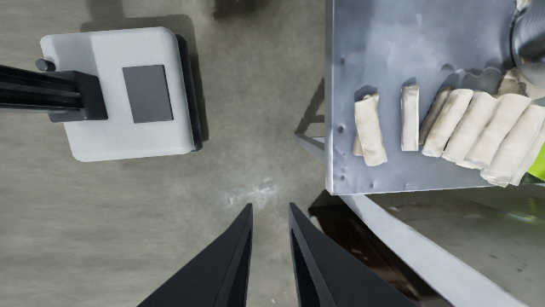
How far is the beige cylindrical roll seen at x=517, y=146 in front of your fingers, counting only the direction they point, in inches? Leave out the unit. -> 4.7
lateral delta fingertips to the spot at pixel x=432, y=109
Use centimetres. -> 25.3 right
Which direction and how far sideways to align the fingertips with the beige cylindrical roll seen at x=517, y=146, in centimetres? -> 32.2 right
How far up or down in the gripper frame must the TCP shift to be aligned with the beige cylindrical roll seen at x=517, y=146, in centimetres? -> 1.0 down
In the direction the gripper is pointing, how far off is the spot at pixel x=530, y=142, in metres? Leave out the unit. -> 0.119
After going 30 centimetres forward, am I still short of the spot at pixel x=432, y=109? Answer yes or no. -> no
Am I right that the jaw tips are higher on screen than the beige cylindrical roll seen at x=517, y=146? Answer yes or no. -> no
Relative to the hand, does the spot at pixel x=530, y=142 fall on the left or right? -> right
